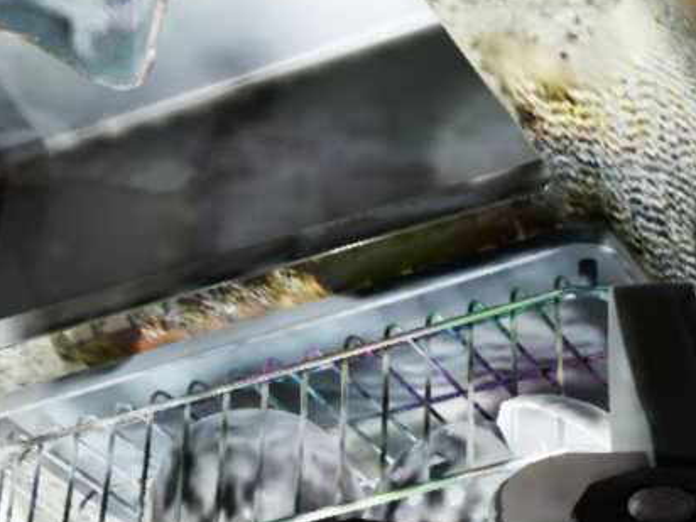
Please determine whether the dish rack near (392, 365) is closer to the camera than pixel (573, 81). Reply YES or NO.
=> NO
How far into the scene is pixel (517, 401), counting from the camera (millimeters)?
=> 915 millimeters
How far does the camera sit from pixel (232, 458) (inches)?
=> 39.9 inches
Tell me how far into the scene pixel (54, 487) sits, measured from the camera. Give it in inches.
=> 47.9 inches
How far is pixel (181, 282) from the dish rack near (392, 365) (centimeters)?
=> 12.9 centimeters
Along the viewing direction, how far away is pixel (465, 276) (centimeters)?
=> 98.6 centimeters
